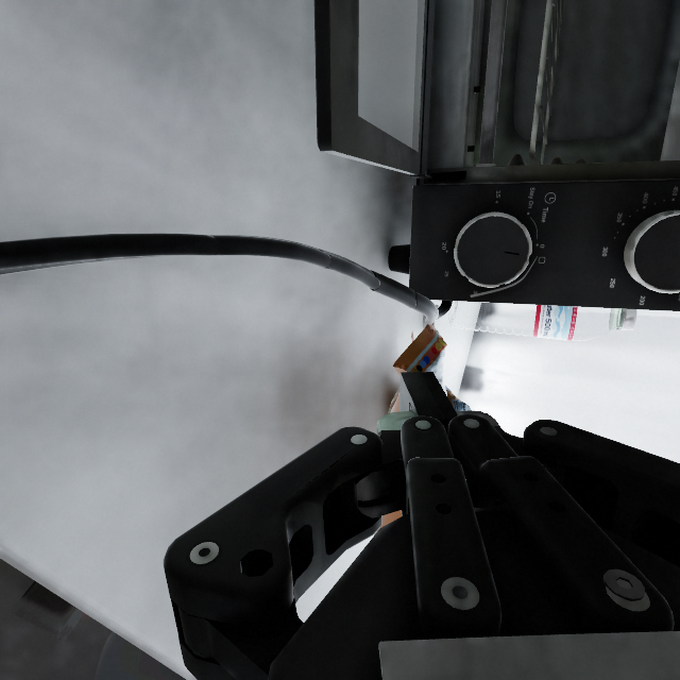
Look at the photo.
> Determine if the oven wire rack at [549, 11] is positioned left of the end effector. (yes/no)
No
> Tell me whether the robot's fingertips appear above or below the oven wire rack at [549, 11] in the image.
Below
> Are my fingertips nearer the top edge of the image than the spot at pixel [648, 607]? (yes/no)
Yes
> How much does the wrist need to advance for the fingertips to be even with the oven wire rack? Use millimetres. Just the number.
122
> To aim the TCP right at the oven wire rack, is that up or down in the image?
up
